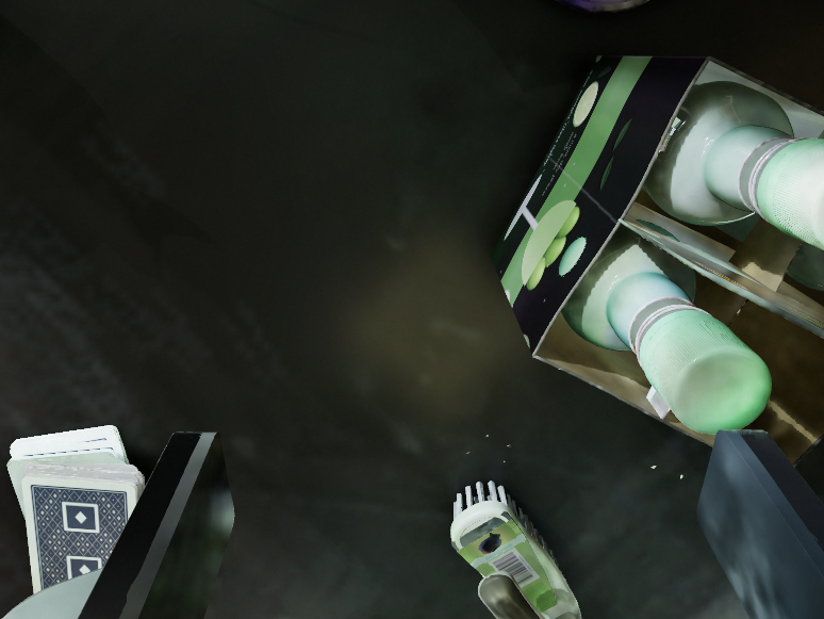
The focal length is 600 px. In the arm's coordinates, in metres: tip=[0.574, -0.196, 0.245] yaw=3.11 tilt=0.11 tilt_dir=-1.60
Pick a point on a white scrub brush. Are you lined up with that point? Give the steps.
White scrub brush: at (545, 601)
Going straight down, the gripper lands at: (430, 194)
Gap right in the image ~ 0.069 m
Gap up in the image ~ -0.235 m
Image right, in the arm's axes = (cos(yaw), sin(yaw)) = (cos(3.11), sin(3.11)) = (-1.000, 0.032)
Image up, in the arm's axes = (-sin(yaw), cos(yaw)) = (-0.032, -1.000)
Move = gap right * image right + gap up * image up = 0.069 * (-1.000, 0.032) + (-0.235) * (-0.032, -1.000) = (-0.061, 0.237) m
New position = tip + move = (0.574, -0.196) + (-0.061, 0.237) = (0.513, 0.041) m
Length of the move = sqrt((-0.061)**2 + 0.237**2) = 0.245 m
Lined up (within 0.02 m)? 0.245 >= 0.02, so no
